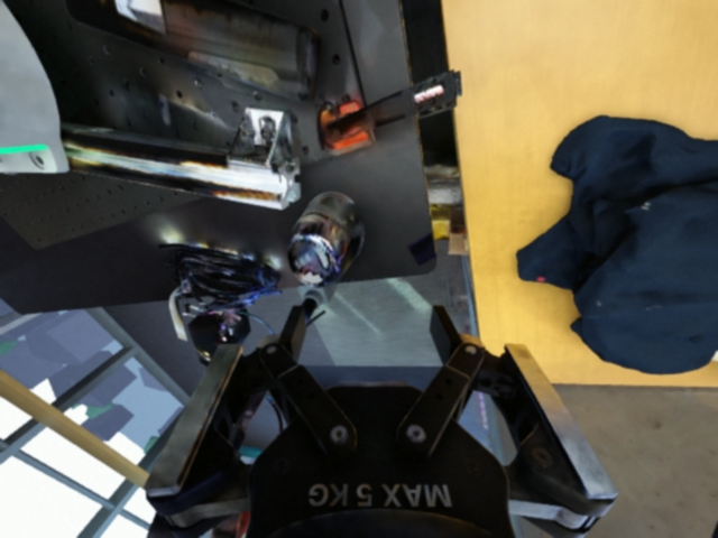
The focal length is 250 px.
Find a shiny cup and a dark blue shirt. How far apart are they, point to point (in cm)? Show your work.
Shiny cup: pixel (340, 232), depth ~ 22.8 cm
Dark blue shirt: pixel (651, 258), depth ~ 20.4 cm
Gap in the image plane ~ 25.8 cm
Depth gap = 22.8 - 20.4 = 2.4 cm
Total distance = sqrt(gap in the image plane**2 + depth gap**2) = sqrt(25.8**2 + 2.4**2) = 25.9 cm
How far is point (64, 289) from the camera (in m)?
0.498
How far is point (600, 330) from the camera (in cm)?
27.5
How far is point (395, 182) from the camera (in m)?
0.236
